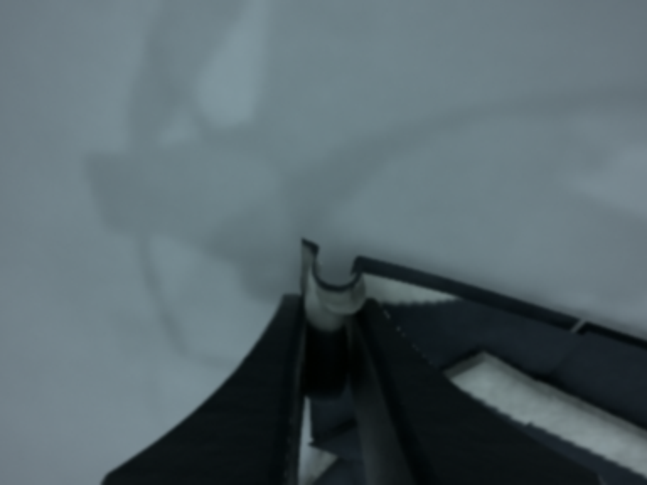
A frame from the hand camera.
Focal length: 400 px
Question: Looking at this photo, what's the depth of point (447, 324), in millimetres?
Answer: Looks like 108mm.

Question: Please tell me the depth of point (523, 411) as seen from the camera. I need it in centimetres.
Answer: Its depth is about 12cm.

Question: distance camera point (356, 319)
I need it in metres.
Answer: 0.10m.

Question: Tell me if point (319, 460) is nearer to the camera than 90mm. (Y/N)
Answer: N

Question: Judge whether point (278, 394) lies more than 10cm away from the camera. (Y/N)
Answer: N

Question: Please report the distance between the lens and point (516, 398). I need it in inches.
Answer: Looks like 4in.

